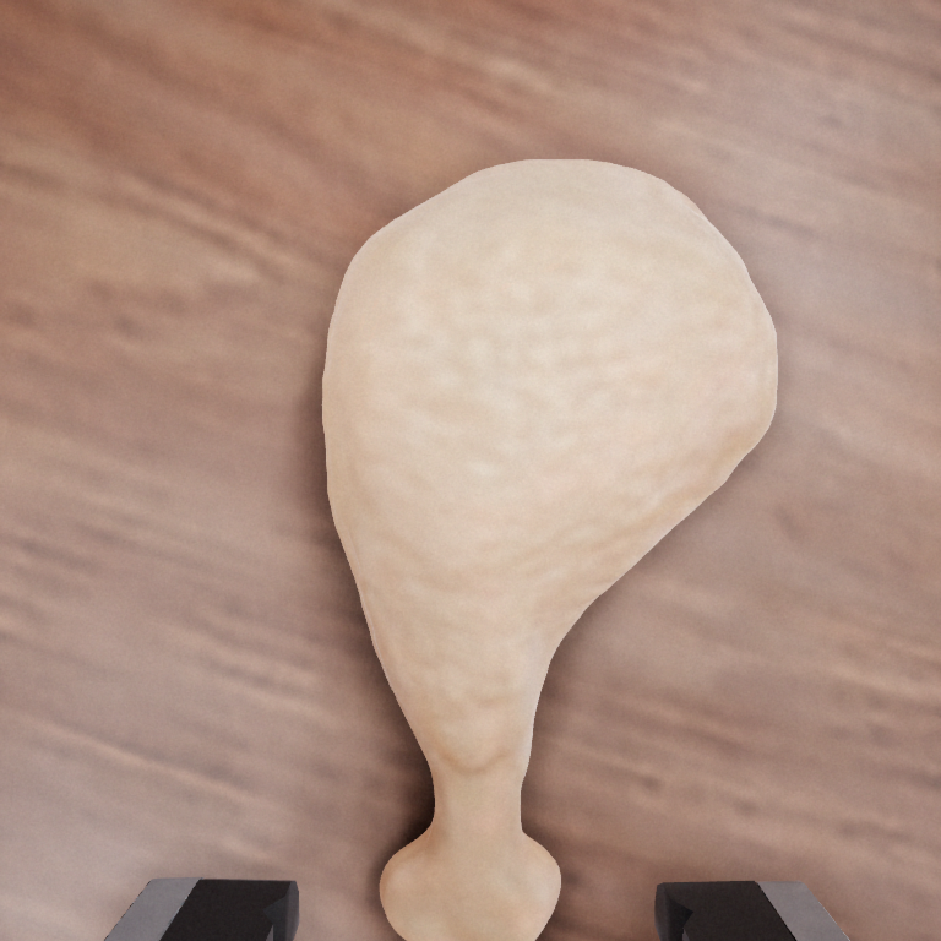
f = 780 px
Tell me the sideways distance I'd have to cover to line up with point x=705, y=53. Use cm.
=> 3.5 centimeters right, more or less.
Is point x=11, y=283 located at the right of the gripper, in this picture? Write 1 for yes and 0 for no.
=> 0
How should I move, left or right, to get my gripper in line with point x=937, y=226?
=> Right!
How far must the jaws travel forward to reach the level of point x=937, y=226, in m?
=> Roughly 0.031 meters.
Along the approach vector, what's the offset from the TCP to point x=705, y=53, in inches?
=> 1.4 inches or so.
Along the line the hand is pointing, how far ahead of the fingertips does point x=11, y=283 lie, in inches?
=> Roughly 1.1 inches.
